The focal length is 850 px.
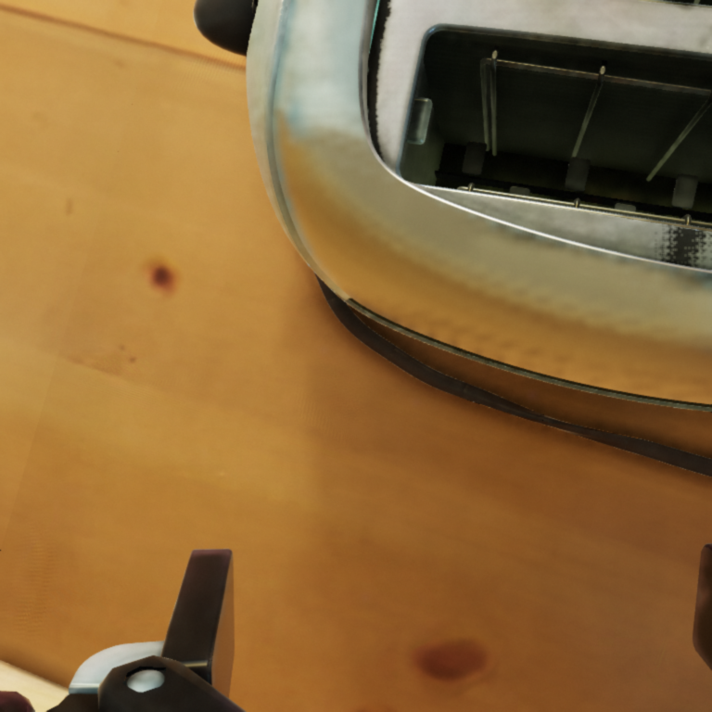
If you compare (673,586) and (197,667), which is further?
(673,586)

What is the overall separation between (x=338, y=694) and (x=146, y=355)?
0.181 m

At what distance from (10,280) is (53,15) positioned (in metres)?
0.132

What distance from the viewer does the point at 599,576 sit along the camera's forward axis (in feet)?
1.209

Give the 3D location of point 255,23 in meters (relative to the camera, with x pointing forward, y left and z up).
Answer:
(0.228, 0.027, 0.089)

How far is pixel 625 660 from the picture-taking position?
366 mm

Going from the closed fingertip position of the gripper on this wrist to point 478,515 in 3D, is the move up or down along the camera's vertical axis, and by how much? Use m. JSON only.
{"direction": "down", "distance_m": 0.029}

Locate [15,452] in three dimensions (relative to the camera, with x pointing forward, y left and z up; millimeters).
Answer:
(420, 167, -48)

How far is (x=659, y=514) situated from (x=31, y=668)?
305 millimetres

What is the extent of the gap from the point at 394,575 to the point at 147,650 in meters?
0.272

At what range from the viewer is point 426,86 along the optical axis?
255mm

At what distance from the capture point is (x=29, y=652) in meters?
0.417

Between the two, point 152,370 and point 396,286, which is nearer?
point 396,286

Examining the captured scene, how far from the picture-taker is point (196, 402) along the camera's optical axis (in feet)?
1.324

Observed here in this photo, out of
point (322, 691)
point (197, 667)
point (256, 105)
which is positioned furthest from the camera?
point (322, 691)

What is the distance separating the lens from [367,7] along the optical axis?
203mm

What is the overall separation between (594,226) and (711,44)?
0.048 meters

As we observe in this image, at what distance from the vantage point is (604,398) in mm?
369

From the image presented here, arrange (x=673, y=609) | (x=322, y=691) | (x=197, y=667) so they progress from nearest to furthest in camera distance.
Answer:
(x=197, y=667), (x=673, y=609), (x=322, y=691)

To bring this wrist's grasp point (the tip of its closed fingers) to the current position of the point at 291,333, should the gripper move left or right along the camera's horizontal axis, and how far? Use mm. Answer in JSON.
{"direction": "left", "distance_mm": 50}

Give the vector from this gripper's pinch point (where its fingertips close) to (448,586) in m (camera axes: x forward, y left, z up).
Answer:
(0.211, -0.021, -0.061)

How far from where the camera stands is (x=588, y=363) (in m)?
0.244

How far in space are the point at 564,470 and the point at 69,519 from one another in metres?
0.235

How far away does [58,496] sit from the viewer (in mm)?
416

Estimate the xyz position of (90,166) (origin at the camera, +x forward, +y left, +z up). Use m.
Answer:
(0.416, 0.129, 0.092)

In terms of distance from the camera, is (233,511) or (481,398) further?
(233,511)

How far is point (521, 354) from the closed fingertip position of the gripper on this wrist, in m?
0.109
